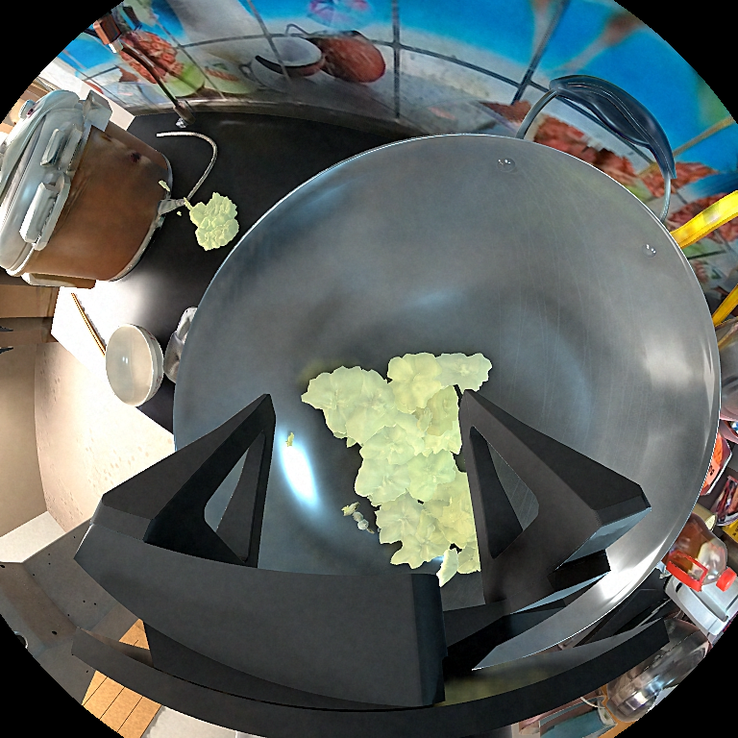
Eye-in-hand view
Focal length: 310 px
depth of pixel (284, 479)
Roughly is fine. 8 inches
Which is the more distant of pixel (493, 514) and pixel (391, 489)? pixel (391, 489)
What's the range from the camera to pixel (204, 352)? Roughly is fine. 6 inches
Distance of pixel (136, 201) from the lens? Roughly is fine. 12 inches
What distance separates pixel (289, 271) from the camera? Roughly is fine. 6 inches
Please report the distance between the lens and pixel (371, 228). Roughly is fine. 6 inches
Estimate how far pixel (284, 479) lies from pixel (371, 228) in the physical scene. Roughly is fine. 7 inches
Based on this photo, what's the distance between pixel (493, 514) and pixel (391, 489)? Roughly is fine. 5 inches
